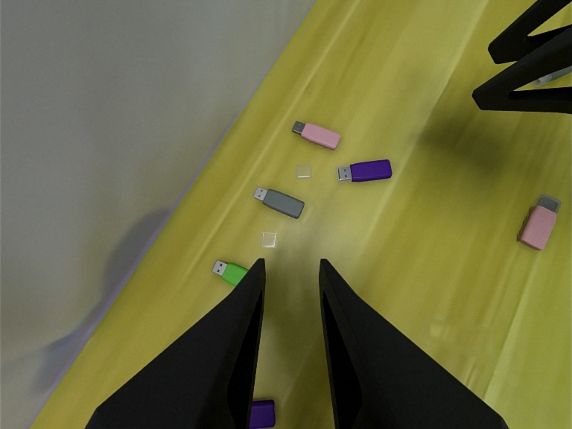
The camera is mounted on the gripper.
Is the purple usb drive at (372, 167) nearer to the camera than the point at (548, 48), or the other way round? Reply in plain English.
Going with the point at (548, 48).
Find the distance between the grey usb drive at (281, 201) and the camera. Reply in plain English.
Depth: 222 mm.
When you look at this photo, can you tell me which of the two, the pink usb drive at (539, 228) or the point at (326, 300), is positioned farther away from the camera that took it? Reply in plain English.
The pink usb drive at (539, 228) is deeper.
